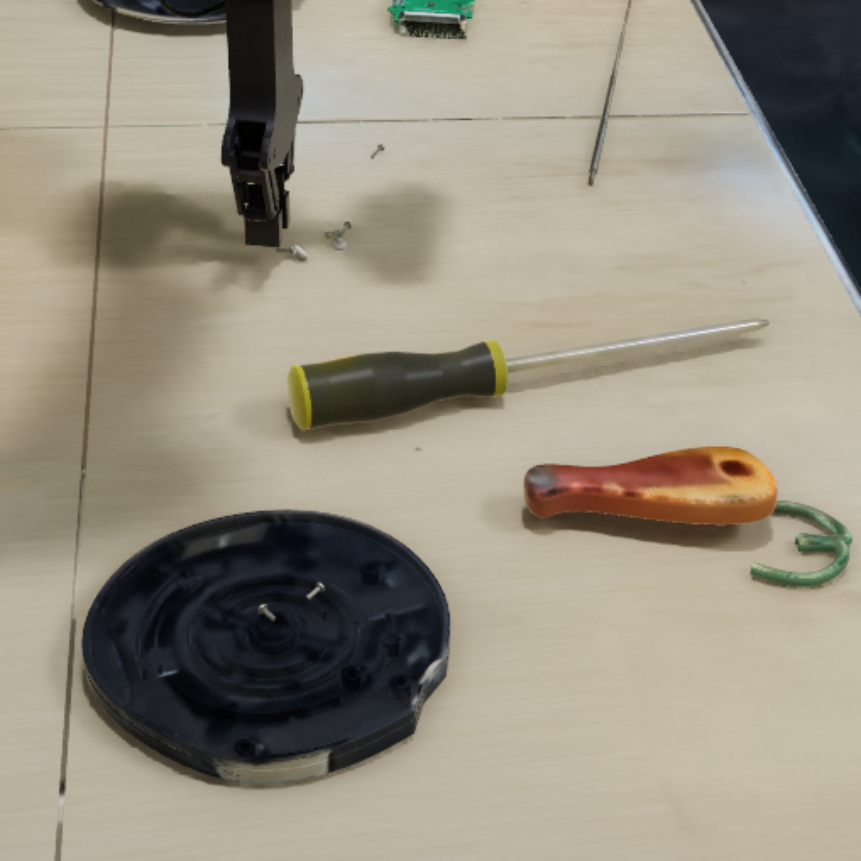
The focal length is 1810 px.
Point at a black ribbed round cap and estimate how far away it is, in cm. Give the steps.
Position in the image: (215, 670)
Opposite edges: (81, 646), (449, 646)
Size in the image = 449 − 81 = 368 px
Actual size ≈ 14.4 cm
Depth = focal length × actual size / size in the image = 1810 × 14.4 / 368 = 70.8 cm
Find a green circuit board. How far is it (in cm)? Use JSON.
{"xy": [427, 0], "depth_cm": 125.3}
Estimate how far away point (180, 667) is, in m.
0.708
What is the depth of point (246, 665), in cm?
70.5
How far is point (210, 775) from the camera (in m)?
0.674
